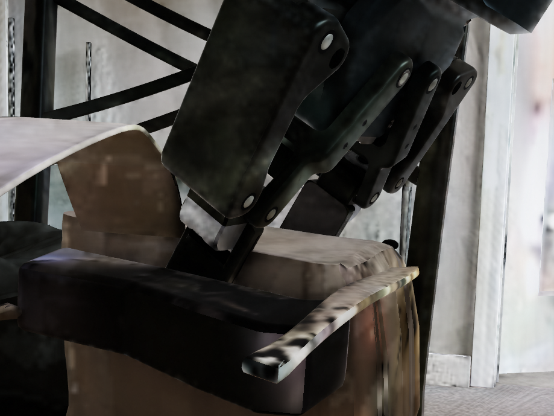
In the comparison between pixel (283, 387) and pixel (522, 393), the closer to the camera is pixel (283, 387).
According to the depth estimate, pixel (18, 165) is 0.12 meters from the camera.
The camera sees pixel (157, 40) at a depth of 2.05 meters.
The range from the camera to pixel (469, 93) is 1.88 meters.
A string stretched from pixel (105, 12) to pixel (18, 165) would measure 2.08 meters.
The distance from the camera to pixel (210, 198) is 0.19 meters.
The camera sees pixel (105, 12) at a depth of 2.07 meters.
